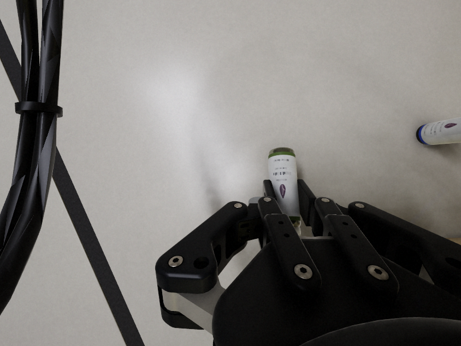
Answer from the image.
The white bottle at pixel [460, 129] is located 0.170 m from the end effector's fingertips.
